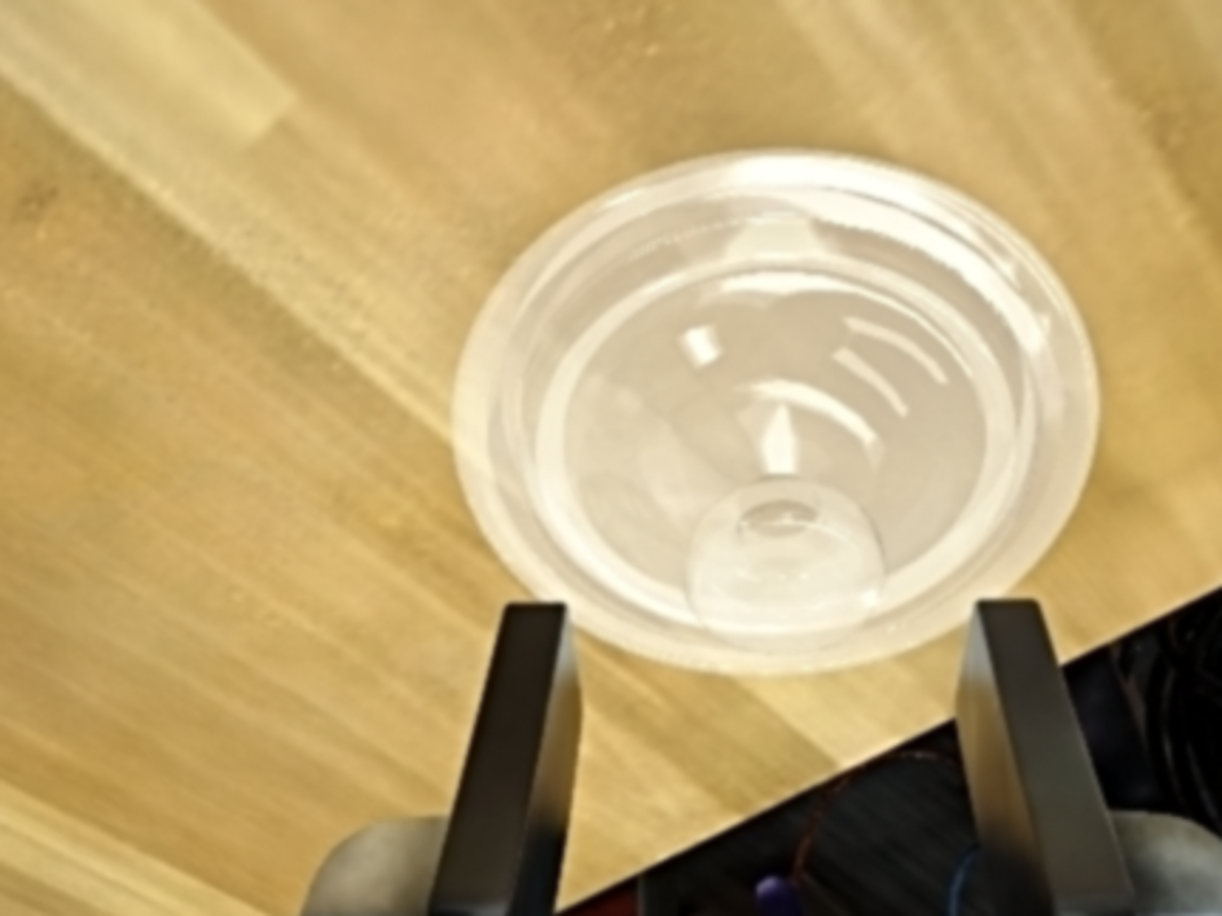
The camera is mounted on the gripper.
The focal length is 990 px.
(1) Can I get the width of the clear round lid at (866, 384)?
Solution: 9.1 cm
